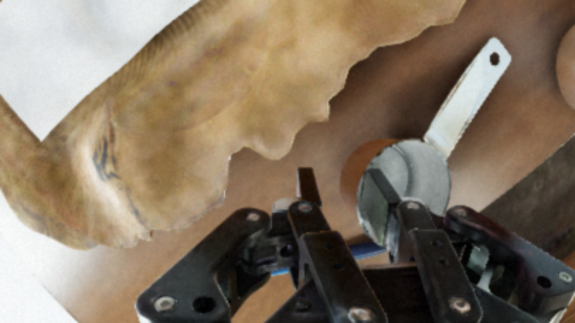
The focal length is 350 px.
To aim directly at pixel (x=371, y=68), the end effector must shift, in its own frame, up.
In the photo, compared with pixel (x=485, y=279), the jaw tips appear higher.
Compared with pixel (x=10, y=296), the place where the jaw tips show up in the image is higher.
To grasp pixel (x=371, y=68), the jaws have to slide right.
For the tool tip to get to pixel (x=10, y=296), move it 357 millimetres left, 193 millimetres down and 91 millimetres forward.
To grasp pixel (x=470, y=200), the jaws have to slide right.
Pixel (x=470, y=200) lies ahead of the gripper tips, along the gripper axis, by 16 millimetres.
